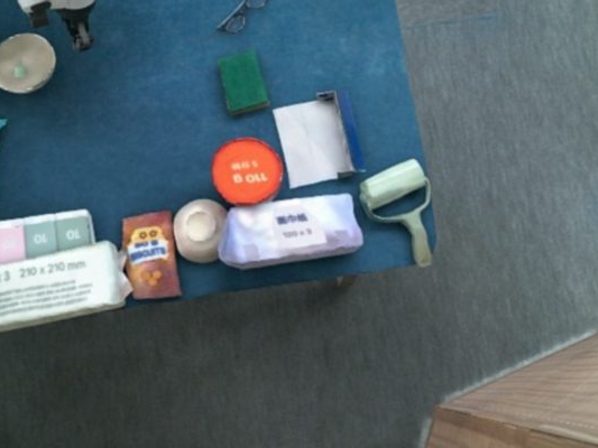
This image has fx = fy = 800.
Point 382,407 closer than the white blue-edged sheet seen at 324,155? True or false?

false

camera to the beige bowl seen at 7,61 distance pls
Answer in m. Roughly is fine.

1.5 m

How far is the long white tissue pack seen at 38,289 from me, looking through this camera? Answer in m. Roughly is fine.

1.3 m

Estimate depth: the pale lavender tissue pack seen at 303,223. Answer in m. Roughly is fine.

1.3 m

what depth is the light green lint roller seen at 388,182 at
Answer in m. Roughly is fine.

1.4 m

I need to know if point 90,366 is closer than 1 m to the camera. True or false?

false

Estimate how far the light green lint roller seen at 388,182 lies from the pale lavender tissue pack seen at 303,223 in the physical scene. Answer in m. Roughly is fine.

0.2 m

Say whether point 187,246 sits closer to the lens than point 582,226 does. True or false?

true

